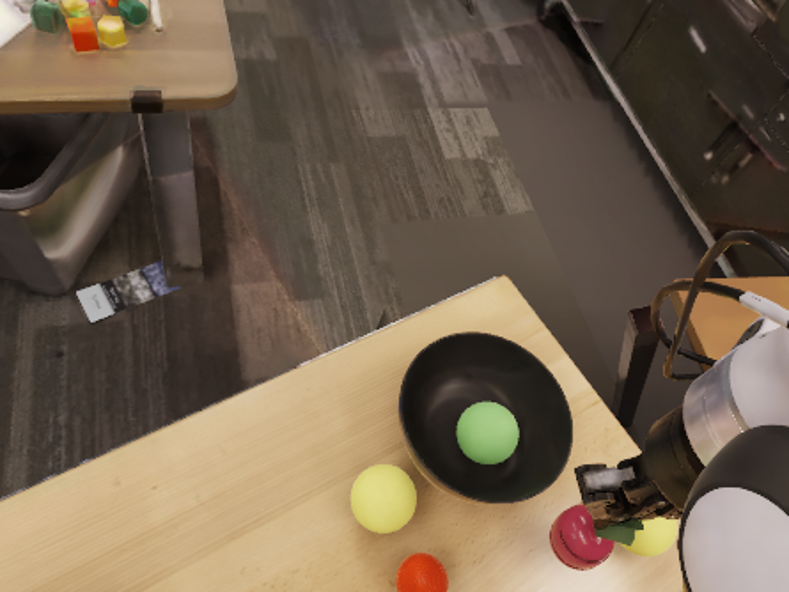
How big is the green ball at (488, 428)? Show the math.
Real size ≈ 5.8 cm
Edge pixels: (488, 402), (488, 464)
Size in pixels = 464 − 402 = 62 px
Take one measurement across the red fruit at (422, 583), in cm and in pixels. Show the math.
Real size ≈ 4.4 cm
Edge pixels: (395, 583), (448, 583)
Size in pixels = 448 − 395 = 53 px
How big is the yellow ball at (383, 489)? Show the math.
Real size ≈ 5.7 cm
Edge pixels: (383, 464), (383, 533)
Size in pixels = 533 − 464 = 69 px
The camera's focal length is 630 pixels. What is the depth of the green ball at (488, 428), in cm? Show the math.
Distance = focal length × real size ÷ size in pixels = 630 × 5.8 ÷ 62 = 58.9 cm
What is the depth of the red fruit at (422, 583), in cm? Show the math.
Distance = focal length × real size ÷ size in pixels = 630 × 4.4 ÷ 53 = 52.3 cm
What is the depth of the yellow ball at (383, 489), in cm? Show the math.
Distance = focal length × real size ÷ size in pixels = 630 × 5.7 ÷ 69 = 52.0 cm
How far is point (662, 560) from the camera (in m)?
0.619
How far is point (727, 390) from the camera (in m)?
0.345
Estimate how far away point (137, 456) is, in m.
0.566
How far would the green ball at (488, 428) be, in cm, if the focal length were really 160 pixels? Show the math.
Distance = focal length × real size ÷ size in pixels = 160 × 5.8 ÷ 62 = 15.0 cm
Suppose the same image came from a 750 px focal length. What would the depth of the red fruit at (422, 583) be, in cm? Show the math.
Distance = focal length × real size ÷ size in pixels = 750 × 4.4 ÷ 53 = 62.3 cm
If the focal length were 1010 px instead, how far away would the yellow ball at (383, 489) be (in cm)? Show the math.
Distance = focal length × real size ÷ size in pixels = 1010 × 5.7 ÷ 69 = 83.4 cm
